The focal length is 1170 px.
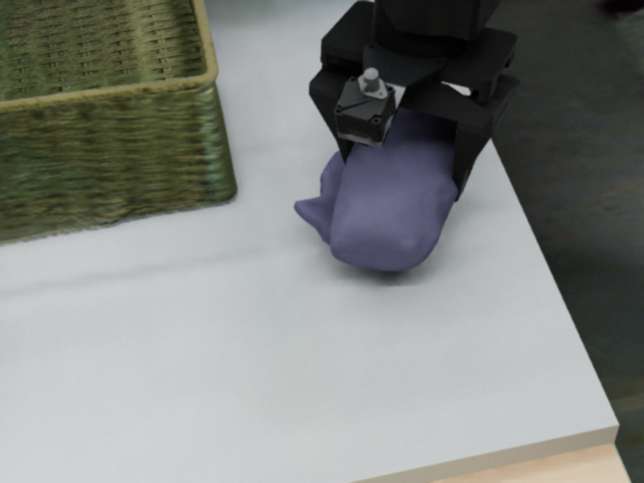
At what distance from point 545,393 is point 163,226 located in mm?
274

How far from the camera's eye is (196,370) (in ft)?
2.307

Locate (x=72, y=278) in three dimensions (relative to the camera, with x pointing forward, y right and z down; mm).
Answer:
(754, -161, 24)

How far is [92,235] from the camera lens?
777 mm

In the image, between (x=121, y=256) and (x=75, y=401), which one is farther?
(x=121, y=256)

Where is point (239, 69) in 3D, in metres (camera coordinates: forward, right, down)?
(0.880, -0.062, -0.129)

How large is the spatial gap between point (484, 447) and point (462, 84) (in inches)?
8.07

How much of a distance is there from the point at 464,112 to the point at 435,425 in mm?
180

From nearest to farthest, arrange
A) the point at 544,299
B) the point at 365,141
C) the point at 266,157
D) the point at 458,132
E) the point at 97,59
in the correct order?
1. the point at 365,141
2. the point at 458,132
3. the point at 544,299
4. the point at 266,157
5. the point at 97,59

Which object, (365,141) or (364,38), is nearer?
(365,141)

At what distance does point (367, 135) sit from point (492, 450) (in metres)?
0.195

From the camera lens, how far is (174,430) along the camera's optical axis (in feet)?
2.221

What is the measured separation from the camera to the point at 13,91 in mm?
861

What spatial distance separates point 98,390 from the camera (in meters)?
0.696

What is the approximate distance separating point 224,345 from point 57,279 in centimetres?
12.4

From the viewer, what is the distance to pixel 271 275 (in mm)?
749

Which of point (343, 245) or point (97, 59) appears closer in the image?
point (343, 245)

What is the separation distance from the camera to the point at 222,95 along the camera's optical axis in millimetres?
862

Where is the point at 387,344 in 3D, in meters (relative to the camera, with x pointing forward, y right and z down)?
(0.711, 0.040, 0.063)

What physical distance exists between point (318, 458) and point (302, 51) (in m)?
0.352

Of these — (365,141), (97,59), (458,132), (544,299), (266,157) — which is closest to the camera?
(365,141)

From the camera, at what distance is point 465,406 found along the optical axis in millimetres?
680

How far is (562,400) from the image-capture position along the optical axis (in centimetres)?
68.0
